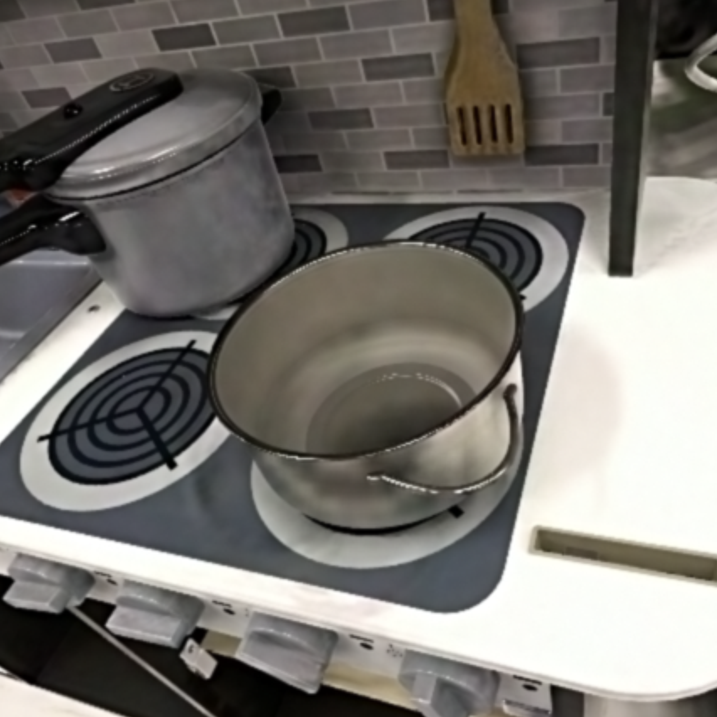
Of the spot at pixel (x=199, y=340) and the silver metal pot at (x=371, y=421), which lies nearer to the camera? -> The closer one is the silver metal pot at (x=371, y=421).
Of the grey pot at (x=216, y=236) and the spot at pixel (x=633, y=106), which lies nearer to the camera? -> The closer one is the spot at pixel (x=633, y=106).
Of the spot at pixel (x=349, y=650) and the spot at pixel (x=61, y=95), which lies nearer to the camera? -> The closer one is the spot at pixel (x=349, y=650).
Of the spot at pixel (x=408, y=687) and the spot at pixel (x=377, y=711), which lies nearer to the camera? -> The closer one is the spot at pixel (x=408, y=687).
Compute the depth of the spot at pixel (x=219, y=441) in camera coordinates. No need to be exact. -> About 29 cm from the camera.
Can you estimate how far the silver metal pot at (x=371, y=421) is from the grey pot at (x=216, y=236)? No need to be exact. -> approx 14 cm
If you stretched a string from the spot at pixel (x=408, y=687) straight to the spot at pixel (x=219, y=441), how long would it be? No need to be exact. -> Close to 13 cm.
